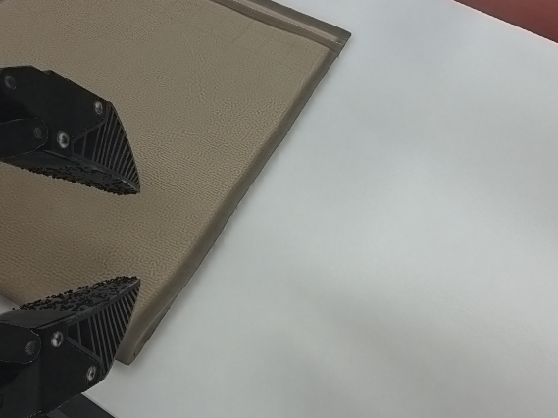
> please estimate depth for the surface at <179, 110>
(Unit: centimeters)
Maybe 36.6 centimeters.
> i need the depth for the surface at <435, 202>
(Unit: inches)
It's 13.9 inches away.
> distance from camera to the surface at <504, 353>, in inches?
11.3 inches.
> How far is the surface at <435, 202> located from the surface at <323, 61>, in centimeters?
Approximately 18.8 centimeters.
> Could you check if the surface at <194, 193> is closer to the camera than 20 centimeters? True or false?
false
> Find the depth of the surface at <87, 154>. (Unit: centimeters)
It's roughly 14.3 centimeters from the lens.
